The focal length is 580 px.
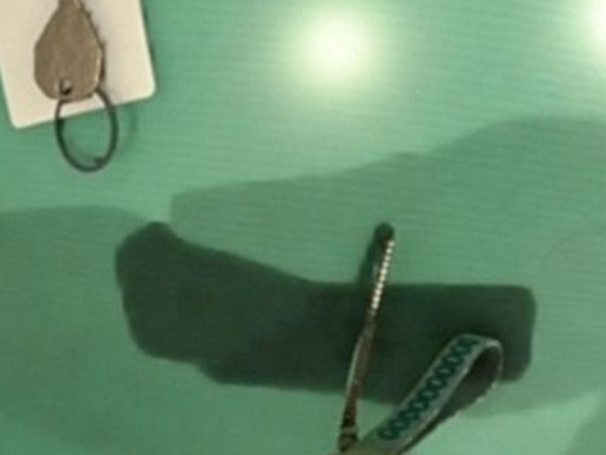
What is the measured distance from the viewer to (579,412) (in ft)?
0.596

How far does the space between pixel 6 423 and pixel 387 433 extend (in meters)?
0.186

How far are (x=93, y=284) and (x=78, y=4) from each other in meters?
0.092

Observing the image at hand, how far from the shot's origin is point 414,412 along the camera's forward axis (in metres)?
0.150

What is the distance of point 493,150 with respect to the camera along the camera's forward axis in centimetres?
15.2

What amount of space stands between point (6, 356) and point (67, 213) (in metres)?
0.079

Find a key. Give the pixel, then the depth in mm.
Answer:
(45,16), 156 mm

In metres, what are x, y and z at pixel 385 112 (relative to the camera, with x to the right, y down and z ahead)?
(0.022, -0.031, 0.154)

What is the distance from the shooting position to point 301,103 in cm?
15.7

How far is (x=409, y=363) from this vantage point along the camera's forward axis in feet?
0.603

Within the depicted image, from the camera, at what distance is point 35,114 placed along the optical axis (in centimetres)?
16.8

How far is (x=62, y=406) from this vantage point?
22.1cm

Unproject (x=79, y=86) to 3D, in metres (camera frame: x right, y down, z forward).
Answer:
(-0.065, -0.040, 0.157)

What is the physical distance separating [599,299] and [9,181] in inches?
7.79

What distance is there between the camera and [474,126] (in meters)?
0.151
